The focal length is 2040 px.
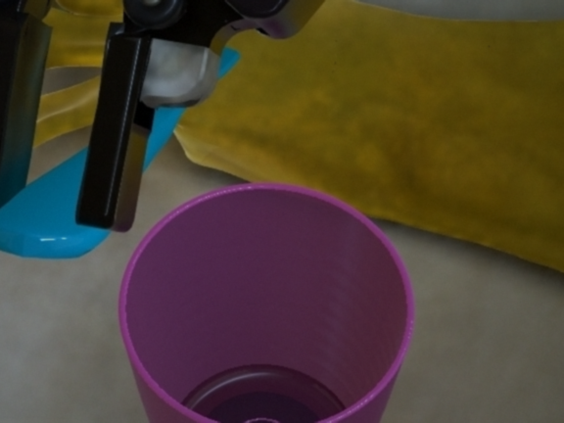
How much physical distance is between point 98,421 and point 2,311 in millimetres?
49

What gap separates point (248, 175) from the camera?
644 millimetres

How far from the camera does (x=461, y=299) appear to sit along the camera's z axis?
0.631 meters

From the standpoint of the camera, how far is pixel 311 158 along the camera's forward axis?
2.080 ft

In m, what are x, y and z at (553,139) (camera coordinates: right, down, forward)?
(0.087, -0.023, 0.657)

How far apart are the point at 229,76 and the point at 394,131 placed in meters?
0.056

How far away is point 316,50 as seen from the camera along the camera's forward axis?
25.79 inches

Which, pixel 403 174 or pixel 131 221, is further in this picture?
pixel 403 174

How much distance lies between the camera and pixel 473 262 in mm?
639

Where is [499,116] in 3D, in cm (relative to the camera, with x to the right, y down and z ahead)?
(7.0, -3.1, 65.7)

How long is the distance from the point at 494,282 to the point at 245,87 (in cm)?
9.9

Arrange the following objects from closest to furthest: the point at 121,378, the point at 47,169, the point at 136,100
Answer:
1. the point at 136,100
2. the point at 121,378
3. the point at 47,169

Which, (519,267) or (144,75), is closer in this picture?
(144,75)

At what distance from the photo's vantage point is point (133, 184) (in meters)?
0.399

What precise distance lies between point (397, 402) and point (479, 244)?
6.4 centimetres

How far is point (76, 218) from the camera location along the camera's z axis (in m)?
0.387

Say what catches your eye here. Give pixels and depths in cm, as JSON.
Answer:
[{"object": "purple cup", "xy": [288, 324], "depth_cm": 59.6}]

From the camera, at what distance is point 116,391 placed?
610 millimetres
